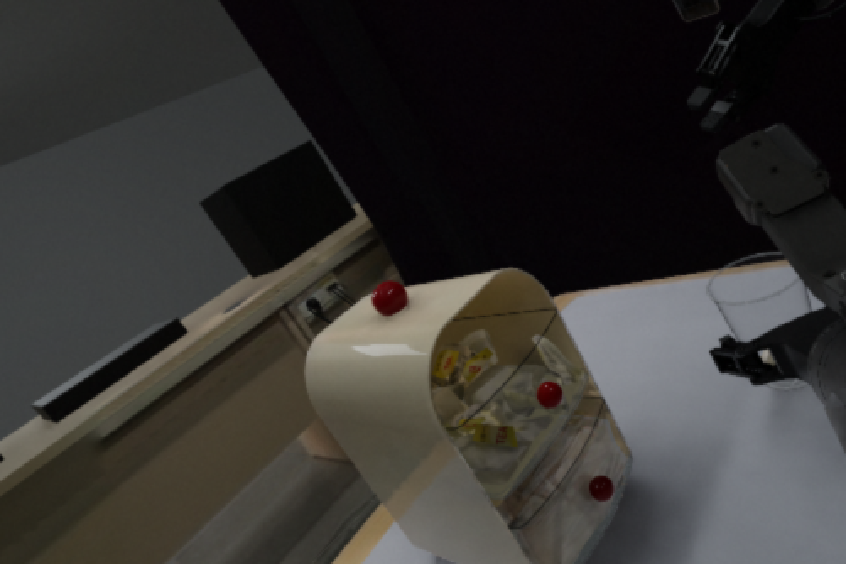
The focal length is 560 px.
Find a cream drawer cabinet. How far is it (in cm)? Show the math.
Pixel: (385, 397)
Opposite edges: (381, 282), (584, 563)
Size in the image = sqrt((584 - 381)**2 + (563 - 282)**2) = 347 px
True size ~ 22.7 cm
Depth = focal length * true size / size in the image = 560 * 22.7 / 347 = 36.6 cm
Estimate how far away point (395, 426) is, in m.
0.352
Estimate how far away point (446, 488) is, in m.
0.359
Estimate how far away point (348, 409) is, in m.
0.386
